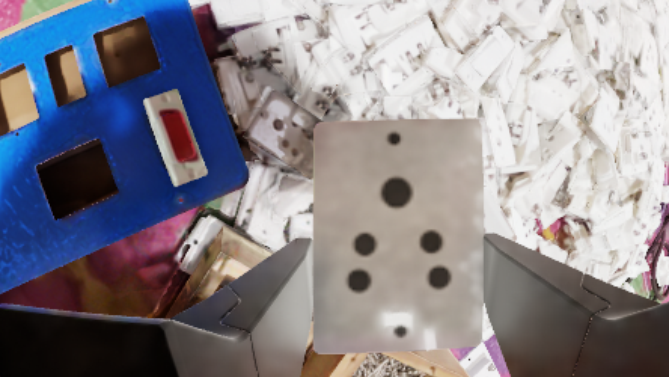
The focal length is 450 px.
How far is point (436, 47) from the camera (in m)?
0.315
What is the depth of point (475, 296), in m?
0.106
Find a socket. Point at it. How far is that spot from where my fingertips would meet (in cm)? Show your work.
Where the fingertips would meet: pixel (389, 255), depth ≈ 11.4 cm
Socket: pixel (407, 186), depth ≈ 10.8 cm
Ahead = object depth - fingertip depth = 10.8 - 11.4 = -0.6 cm
Right of the fingertips ≈ 0.4 cm
Down from the fingertips ≈ -1.8 cm
Distance = √(ahead² + right² + down²) = √((-0.6)² + 0.4² + (-1.8)²) = 1.9 cm
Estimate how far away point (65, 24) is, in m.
0.225
